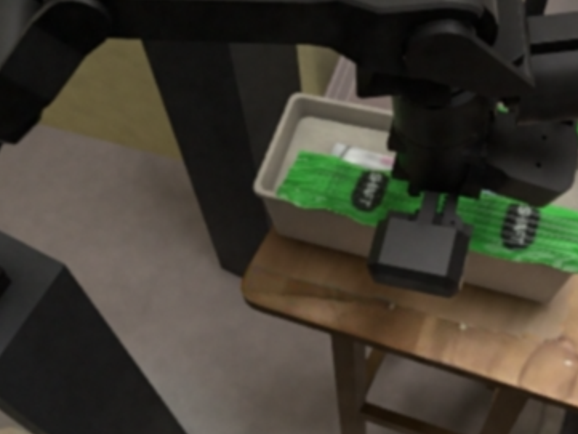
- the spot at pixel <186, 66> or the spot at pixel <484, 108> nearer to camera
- The spot at pixel <484, 108>.
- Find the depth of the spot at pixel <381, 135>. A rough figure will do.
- 75 centimeters.
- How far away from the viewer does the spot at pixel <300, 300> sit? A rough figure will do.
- 75 centimeters.
